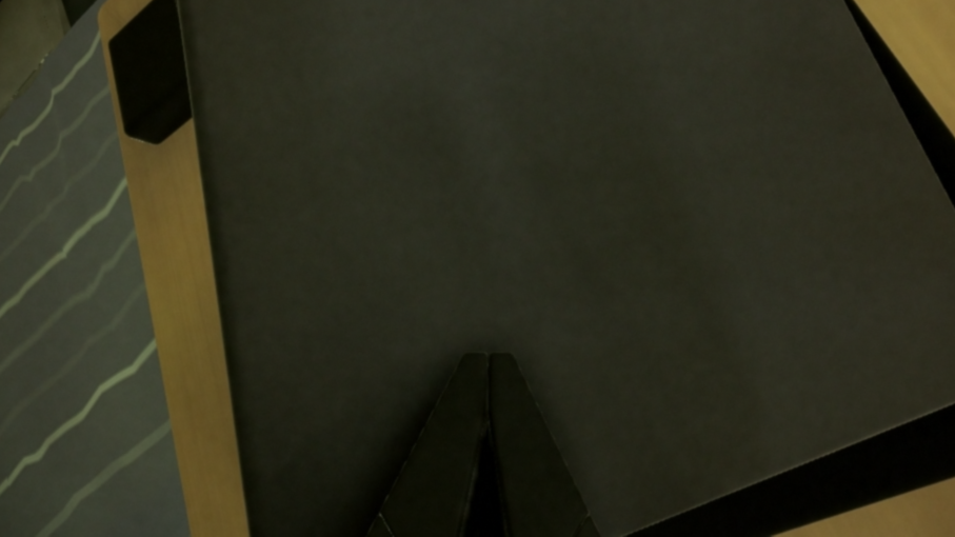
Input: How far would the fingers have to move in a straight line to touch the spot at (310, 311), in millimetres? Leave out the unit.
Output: 33
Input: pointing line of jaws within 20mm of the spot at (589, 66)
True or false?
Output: False.
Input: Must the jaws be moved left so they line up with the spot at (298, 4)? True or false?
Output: True.
